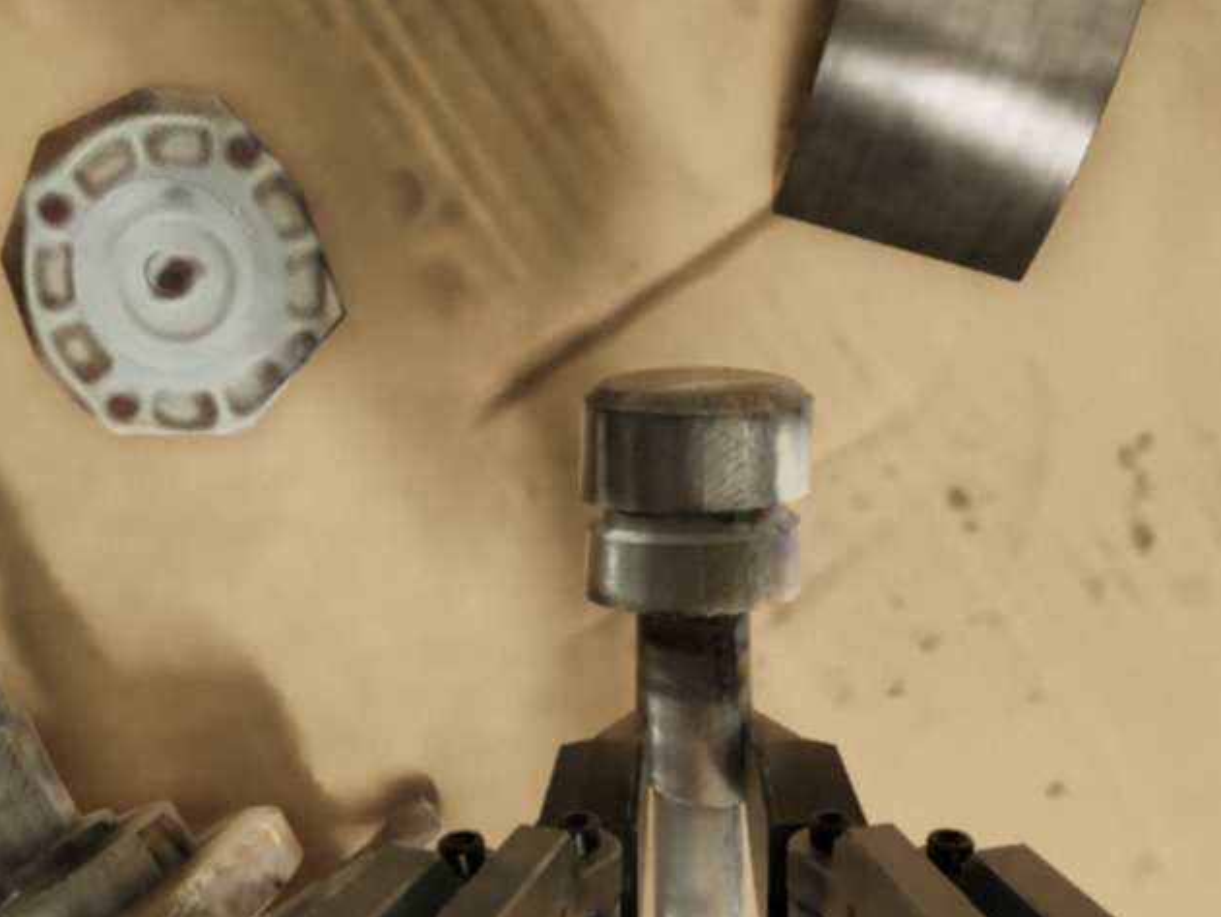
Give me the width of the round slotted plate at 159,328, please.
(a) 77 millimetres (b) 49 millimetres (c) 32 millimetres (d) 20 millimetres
a
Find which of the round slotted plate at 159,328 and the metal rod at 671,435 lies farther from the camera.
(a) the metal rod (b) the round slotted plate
b
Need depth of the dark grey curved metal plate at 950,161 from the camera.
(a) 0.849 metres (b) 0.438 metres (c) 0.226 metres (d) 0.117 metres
c
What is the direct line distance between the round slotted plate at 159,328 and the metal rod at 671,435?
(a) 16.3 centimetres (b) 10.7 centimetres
a
